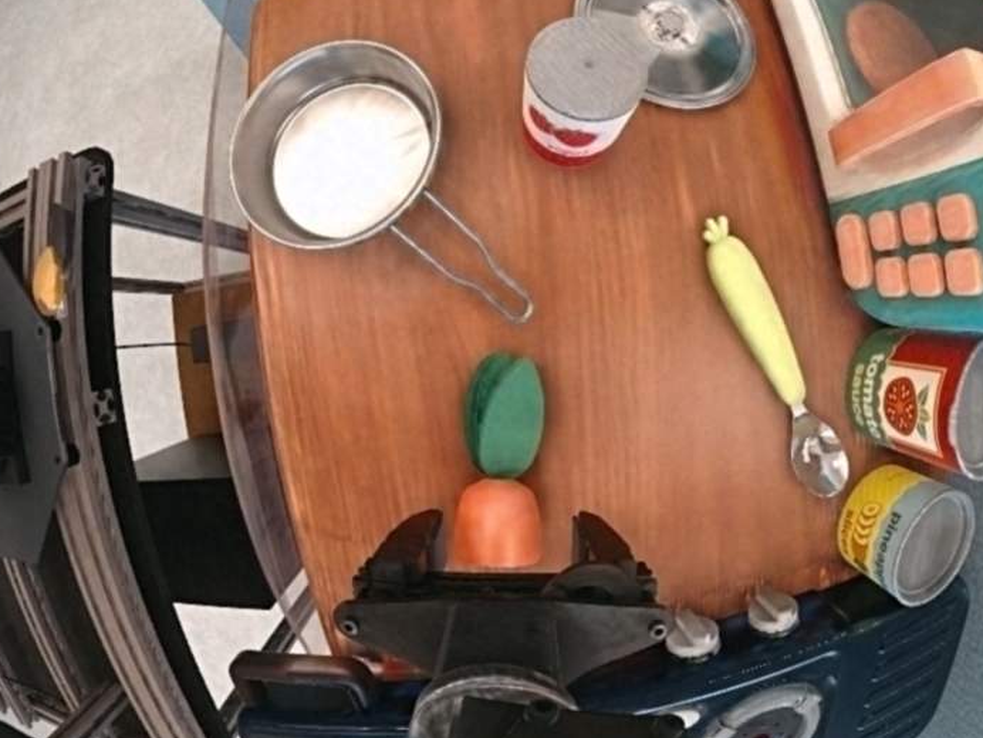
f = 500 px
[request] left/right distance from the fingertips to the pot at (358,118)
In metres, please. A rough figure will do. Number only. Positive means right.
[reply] -0.07
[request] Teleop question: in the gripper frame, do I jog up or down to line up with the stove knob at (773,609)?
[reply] down
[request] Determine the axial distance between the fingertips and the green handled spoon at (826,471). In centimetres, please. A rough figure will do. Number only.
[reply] 3
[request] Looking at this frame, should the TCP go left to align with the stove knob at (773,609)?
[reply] no
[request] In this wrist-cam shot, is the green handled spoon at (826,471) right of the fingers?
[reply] yes
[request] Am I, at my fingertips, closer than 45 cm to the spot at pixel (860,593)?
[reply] yes
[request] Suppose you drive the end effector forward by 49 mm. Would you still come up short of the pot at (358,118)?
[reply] no
